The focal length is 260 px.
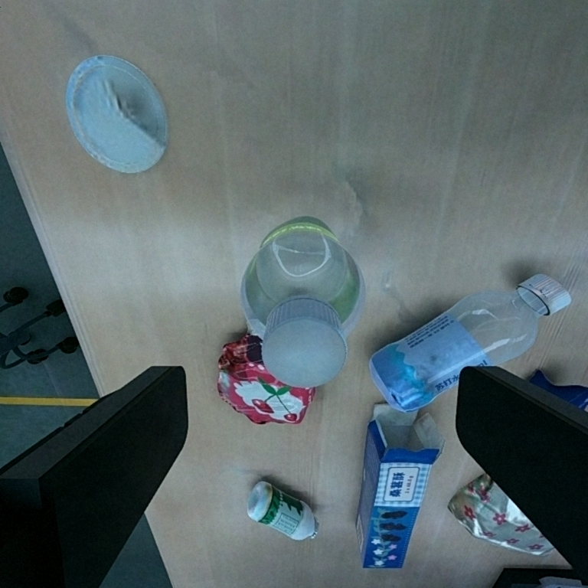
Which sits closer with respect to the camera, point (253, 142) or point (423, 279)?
point (253, 142)

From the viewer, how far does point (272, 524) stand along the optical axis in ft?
1.088

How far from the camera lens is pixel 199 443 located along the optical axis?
0.334 metres

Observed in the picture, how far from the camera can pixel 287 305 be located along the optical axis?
9.5 centimetres

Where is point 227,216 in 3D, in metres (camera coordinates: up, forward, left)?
(0.067, 0.225, 0.057)

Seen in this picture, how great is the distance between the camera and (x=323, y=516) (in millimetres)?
390

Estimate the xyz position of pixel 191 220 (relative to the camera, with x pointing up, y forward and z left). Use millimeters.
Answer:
(64, 227, 89)

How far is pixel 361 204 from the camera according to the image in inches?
8.61

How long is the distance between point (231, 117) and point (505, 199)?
0.230 m

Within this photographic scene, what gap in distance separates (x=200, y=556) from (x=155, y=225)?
0.548m

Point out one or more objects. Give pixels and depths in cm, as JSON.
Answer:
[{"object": "clear bottle", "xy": [456, 339], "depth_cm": 21.2}, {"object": "round flat lid", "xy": [129, 143], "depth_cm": 20.3}, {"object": "blue cookie package", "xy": [388, 474], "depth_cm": 27.7}]

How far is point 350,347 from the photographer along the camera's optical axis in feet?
0.898

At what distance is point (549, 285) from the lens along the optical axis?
0.202 m

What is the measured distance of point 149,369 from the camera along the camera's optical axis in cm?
6.2

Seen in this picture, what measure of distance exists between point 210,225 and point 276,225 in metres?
0.057

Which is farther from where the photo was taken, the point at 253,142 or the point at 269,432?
the point at 269,432

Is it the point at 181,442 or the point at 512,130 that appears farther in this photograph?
the point at 512,130

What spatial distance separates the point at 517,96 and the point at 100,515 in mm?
300
